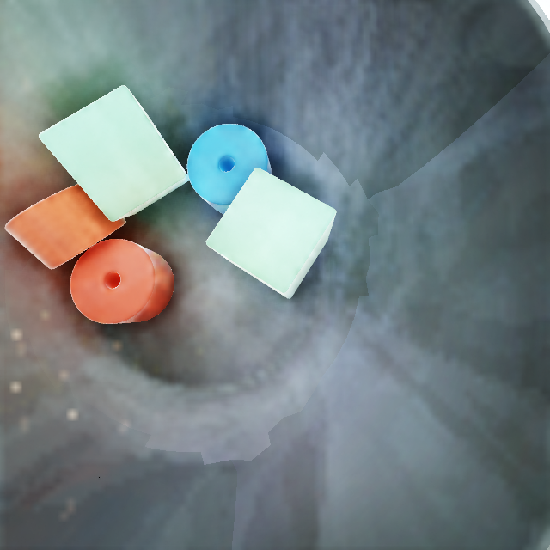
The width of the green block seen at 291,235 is 0.04 metres.
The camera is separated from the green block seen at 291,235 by 0.08 metres.
